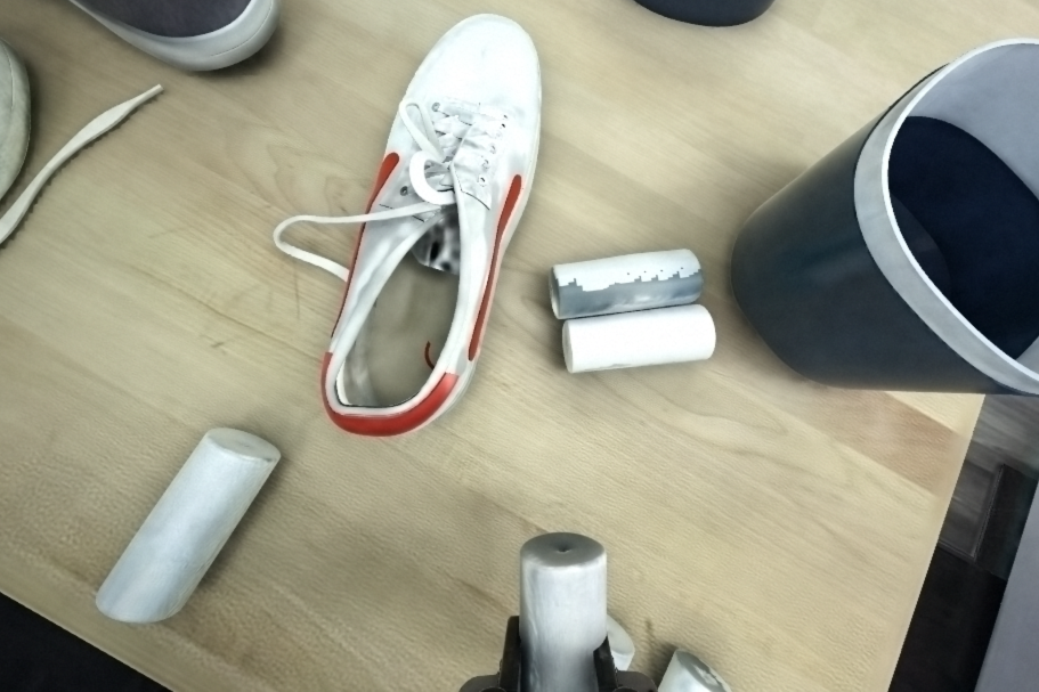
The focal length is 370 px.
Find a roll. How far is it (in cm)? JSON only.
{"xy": [560, 570], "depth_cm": 13.0}
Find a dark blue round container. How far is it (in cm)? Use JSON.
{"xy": [909, 208], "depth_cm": 24.1}
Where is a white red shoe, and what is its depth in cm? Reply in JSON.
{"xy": [425, 222], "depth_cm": 16.6}
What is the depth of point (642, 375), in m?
0.225
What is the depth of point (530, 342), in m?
0.223
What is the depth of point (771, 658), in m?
0.208
